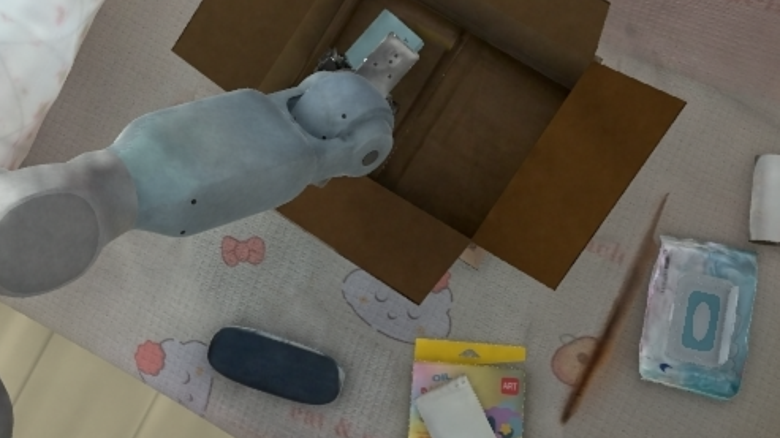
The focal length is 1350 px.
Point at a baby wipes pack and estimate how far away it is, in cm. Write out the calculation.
Location: (709, 312)
Edge pixels: (687, 390), (711, 242)
Size in pixels = √((711 − 687)² + (390 − 242)²) = 150 px
Physical size ≈ 16.9 cm
Distance from the camera = focal length × physical size ÷ size in pixels = 1350 × 16.9 ÷ 150 = 152.1 cm
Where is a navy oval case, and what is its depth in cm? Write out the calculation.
Location: (325, 375)
Edge pixels: (208, 344), (341, 386)
Size in pixels = √((341 − 208)² + (386 − 344)²) = 139 px
Physical size ≈ 16.3 cm
Distance from the camera = focal length × physical size ÷ size in pixels = 1350 × 16.3 ÷ 139 = 158.3 cm
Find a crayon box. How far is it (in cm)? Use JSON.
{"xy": [507, 407], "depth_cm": 153.0}
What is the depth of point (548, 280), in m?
1.312
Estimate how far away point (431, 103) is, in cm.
160.9
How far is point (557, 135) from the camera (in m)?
1.394
